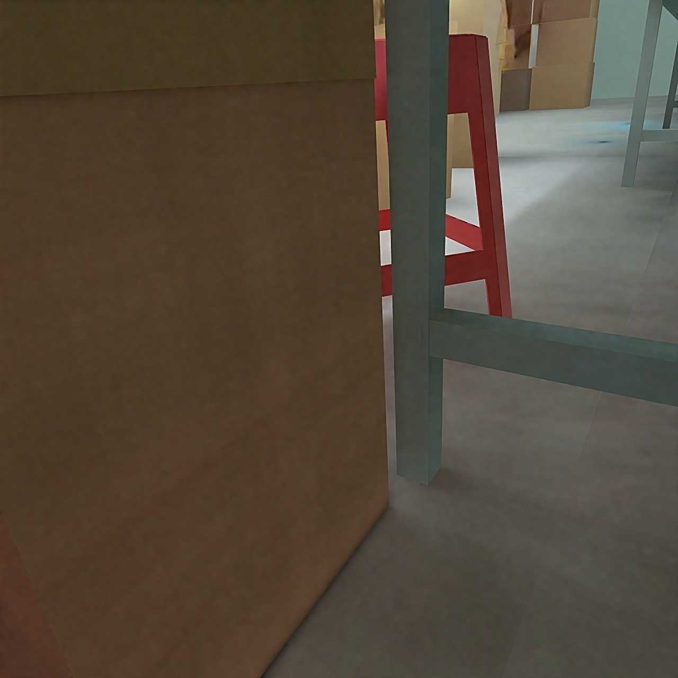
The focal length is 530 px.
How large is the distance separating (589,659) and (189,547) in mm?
331

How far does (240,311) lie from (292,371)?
0.077m

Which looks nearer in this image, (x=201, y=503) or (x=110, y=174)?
(x=110, y=174)

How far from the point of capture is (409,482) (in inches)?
24.69

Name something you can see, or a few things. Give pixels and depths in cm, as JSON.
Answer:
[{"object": "red stool", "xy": [466, 73], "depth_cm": 72.1}]

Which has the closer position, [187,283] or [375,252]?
[187,283]

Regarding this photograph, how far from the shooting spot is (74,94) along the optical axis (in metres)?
0.222

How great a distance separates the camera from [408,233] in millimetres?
506

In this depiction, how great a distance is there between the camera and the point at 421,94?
0.449 m

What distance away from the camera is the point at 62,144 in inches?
8.72

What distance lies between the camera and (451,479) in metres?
0.627

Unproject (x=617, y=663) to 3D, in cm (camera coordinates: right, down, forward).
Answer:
(21.9, 25.5, 41.9)

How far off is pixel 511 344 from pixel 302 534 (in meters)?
0.253

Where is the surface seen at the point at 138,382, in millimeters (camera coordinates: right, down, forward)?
(-103, 22, 275)

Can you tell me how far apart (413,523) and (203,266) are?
1.282 ft

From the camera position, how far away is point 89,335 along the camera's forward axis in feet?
0.811

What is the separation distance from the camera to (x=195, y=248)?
292 mm

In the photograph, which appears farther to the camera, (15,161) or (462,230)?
(462,230)
